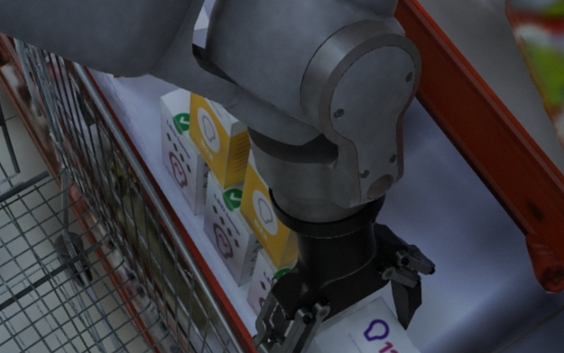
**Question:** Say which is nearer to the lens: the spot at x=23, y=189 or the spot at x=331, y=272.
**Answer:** the spot at x=331, y=272

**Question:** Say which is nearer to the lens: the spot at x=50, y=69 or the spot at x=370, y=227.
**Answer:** the spot at x=370, y=227

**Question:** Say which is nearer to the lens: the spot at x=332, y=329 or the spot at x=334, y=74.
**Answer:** the spot at x=334, y=74

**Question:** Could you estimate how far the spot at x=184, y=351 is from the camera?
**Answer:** 94.8 centimetres

